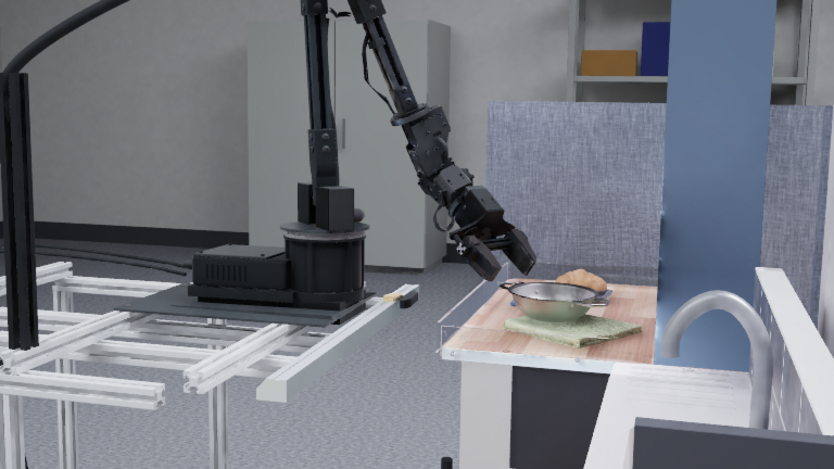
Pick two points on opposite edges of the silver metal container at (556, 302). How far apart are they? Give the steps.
Physical size ≈ 10.0 cm
Edges: (514, 302), (610, 302)
Size in the image = 610 − 514 = 96 px
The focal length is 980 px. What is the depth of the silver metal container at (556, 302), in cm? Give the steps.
Distance = focal length × physical size ÷ size in the image = 980 × 10.0 ÷ 96 = 102.1 cm
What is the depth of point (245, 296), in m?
1.121
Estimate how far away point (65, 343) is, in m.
1.004
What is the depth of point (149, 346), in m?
1.039
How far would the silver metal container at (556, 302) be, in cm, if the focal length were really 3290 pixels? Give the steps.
Distance = focal length × physical size ÷ size in the image = 3290 × 10.0 ÷ 96 = 342.7 cm
